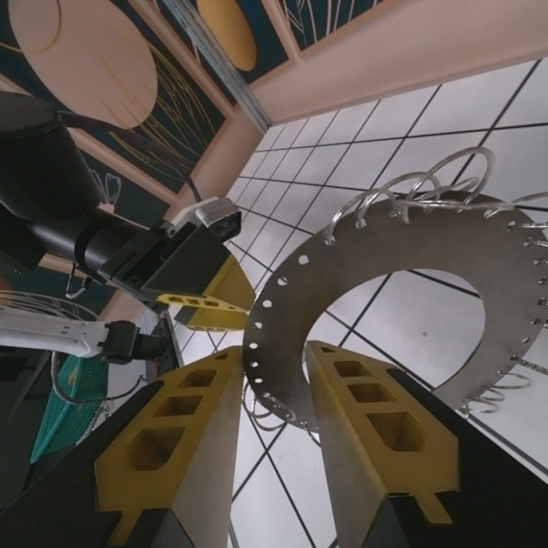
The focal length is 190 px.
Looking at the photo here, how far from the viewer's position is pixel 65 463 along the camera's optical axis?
1.41 inches

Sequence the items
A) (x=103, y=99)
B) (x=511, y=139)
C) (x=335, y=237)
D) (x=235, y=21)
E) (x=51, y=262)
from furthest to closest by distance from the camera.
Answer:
(x=51, y=262), (x=103, y=99), (x=235, y=21), (x=511, y=139), (x=335, y=237)

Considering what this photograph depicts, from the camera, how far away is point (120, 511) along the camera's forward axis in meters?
0.03

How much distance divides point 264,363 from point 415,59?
1.752ft

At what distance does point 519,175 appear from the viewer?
20.0 cm

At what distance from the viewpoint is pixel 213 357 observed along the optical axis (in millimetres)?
77

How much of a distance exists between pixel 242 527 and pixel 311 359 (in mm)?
330

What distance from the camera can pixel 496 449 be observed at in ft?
0.11

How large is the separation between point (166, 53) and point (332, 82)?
17.97 inches

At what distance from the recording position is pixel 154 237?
0.14 meters

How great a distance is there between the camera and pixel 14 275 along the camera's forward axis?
0.17 metres

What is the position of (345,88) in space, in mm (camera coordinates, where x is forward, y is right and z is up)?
(437, 165, 428)

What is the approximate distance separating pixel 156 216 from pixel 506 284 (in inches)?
31.21

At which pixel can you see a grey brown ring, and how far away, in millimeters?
(415, 238), 67 millimeters

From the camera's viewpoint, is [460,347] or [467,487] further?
[460,347]

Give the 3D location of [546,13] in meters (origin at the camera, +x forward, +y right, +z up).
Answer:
(0.224, 0.323, 0.307)

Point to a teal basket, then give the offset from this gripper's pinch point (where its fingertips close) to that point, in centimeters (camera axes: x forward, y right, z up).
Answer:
(57, 442), offset (50.1, -67.8, -49.0)

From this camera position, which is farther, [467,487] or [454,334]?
[454,334]

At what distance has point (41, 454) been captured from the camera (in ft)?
1.88
